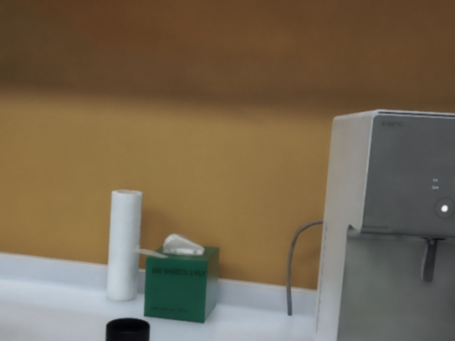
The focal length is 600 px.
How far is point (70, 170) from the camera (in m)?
1.256
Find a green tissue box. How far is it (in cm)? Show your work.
Location: (187, 267)
Endpoints: (172, 319), (176, 234)
Size in pixels = √((176 - 172)² + (319 - 234)²) = 85 px
True size ≈ 15.7 cm
Distance from the camera = focal length · true size / size in pixels = 600 · 15.7 / 85 = 110.8 cm
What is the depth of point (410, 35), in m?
1.086
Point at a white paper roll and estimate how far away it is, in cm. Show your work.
Location: (123, 290)
Endpoints: (121, 301), (127, 189)
Size in pixels = √((127 - 121)² + (301 - 189)²) = 112 px
True size ≈ 22.1 cm
Distance from the camera = focal length · true size / size in pixels = 600 · 22.1 / 112 = 118.4 cm
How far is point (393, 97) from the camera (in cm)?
110.7
